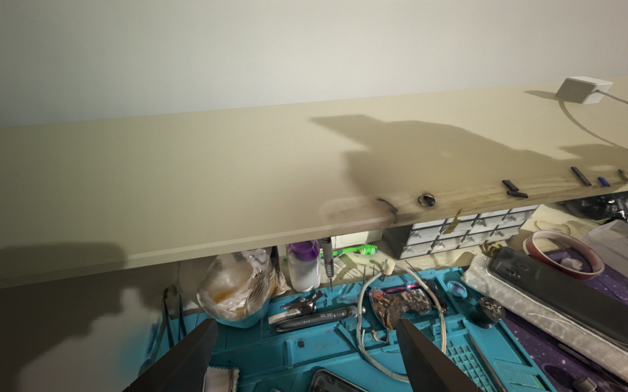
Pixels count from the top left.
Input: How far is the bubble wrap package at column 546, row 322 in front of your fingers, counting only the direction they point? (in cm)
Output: 12.7
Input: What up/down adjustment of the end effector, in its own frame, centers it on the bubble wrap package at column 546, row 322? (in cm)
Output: 13.8 down
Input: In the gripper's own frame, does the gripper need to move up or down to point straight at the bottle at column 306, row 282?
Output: down
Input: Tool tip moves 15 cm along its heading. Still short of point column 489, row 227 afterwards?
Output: yep
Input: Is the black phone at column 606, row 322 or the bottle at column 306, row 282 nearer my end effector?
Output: bottle
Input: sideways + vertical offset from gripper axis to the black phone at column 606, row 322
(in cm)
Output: 36.0 to the right and 13.8 down
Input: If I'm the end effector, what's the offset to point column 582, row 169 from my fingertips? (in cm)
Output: 24.9 to the right, 5.3 up and 11.8 forward
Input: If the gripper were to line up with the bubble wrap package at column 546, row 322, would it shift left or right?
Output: right
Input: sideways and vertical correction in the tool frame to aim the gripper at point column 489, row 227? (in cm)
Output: 28.0 to the right and 6.1 down
